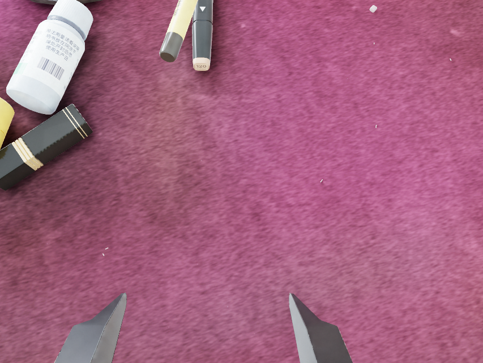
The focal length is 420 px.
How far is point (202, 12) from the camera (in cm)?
30.9
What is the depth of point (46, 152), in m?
0.28
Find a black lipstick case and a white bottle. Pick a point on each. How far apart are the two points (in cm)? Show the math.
Black lipstick case: pixel (21, 164), depth ≈ 27.1 cm
White bottle: pixel (34, 68), depth ≈ 27.4 cm
Difference across the image ≈ 6.2 cm
Depth difference = 27.4 - 27.1 = 0.3 cm
Straight-line distance = √(difference across the image² + depth difference²) = √(6.2² + 0.3²) = 6.2 cm
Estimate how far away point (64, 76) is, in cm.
28.7
